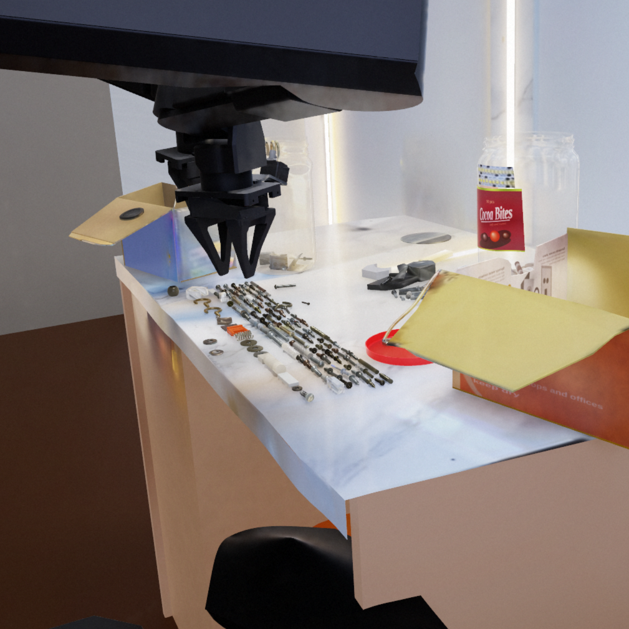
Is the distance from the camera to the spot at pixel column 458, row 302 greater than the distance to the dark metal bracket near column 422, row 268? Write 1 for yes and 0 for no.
0

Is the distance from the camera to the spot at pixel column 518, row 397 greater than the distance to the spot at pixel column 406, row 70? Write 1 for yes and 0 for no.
1

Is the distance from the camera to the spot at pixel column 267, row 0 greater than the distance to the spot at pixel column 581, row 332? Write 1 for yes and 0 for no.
0

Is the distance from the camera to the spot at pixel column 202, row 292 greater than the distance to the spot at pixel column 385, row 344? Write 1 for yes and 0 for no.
1

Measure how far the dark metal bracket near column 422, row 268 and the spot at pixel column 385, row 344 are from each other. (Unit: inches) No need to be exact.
11 inches

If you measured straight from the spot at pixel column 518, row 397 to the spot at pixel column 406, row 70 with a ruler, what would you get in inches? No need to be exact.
13 inches

